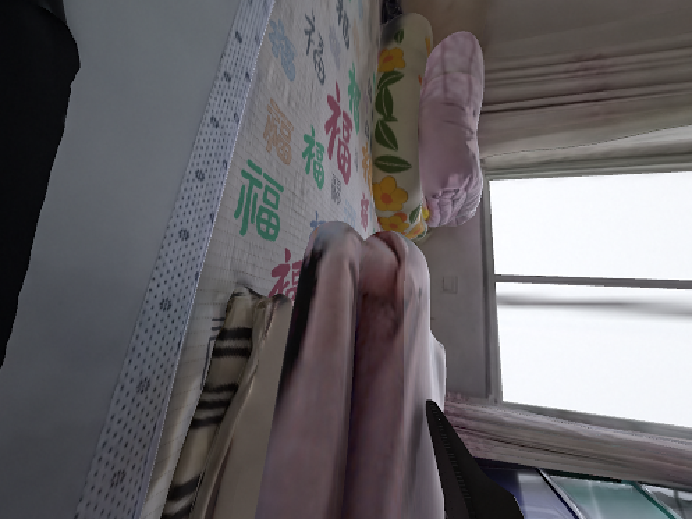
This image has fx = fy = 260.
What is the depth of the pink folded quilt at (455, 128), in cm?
94.3
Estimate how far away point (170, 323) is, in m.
0.204
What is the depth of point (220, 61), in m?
0.251
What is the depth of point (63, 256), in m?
0.142
